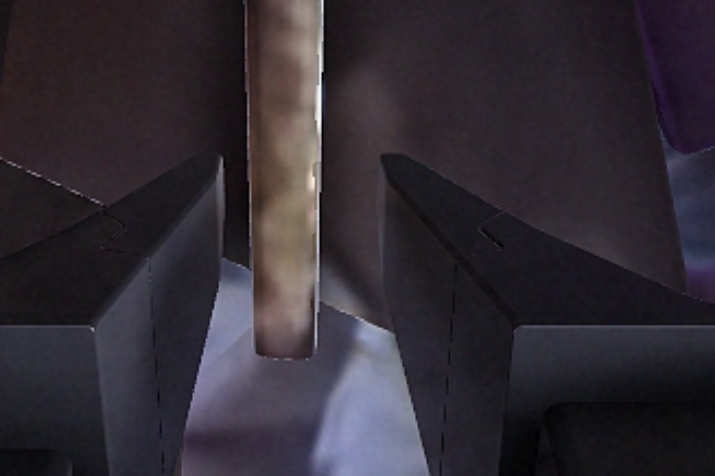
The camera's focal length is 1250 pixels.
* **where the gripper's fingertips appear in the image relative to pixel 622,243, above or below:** above
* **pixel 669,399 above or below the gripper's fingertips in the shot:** below
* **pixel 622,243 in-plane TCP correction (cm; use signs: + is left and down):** [-6.7, +5.2]
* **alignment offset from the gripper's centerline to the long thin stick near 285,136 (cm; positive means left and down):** [+0.3, +2.3]
